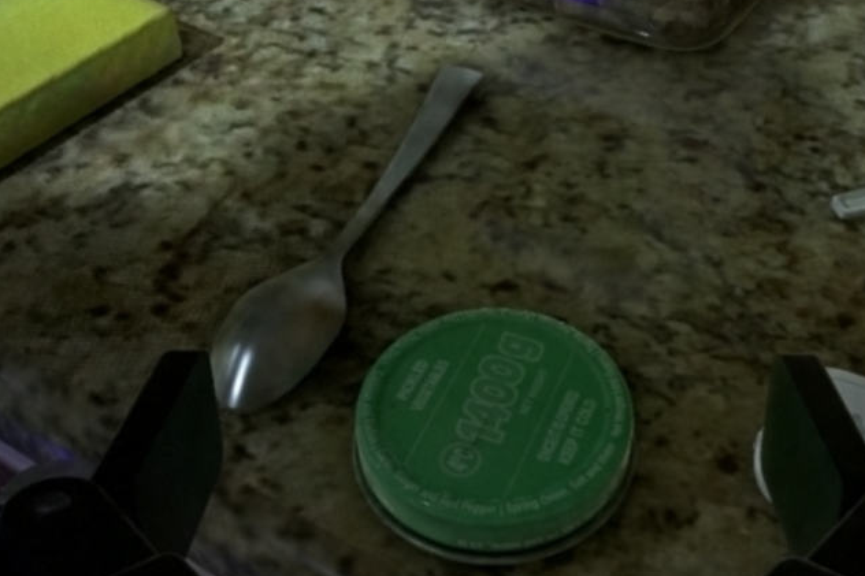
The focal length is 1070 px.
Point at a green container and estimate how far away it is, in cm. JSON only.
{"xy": [516, 390], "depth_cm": 27.7}
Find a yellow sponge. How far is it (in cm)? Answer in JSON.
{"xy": [81, 40], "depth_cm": 38.5}
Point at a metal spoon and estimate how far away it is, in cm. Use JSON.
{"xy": [249, 348], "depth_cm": 29.3}
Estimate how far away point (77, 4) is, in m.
0.403
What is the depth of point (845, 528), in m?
0.118
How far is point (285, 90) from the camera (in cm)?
40.1
